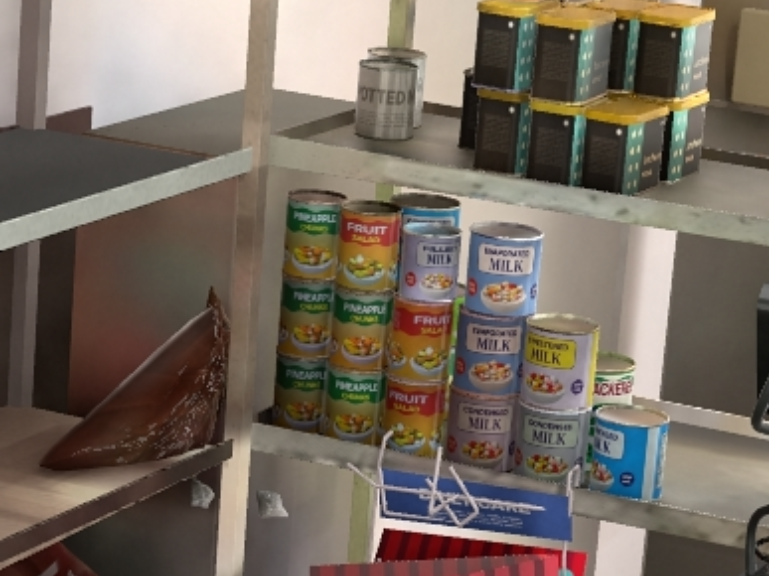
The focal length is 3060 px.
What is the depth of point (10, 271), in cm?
311.8
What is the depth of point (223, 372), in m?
3.101
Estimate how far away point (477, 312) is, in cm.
297.4
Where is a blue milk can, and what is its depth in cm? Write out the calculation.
Pixel: (491, 273)
Edges: (467, 267), (538, 273)
Apparent size = √((538 − 467)² + (273 − 267)²) = 71 px
Physical size ≈ 6.9 cm
Depth = focal length × physical size / apparent size = 3060 × 6.9 / 71 = 297.4 cm
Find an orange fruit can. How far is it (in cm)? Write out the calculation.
Pixel: (430, 364)
Edges: (417, 383), (424, 304)
Apparent size = √((424 − 417)² + (383 − 304)²) = 79 px
Physical size ≈ 8.0 cm
Depth = focal length × physical size / apparent size = 3060 × 8.0 / 79 = 309.9 cm
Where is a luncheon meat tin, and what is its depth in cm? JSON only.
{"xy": [613, 138], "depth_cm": 290.0}
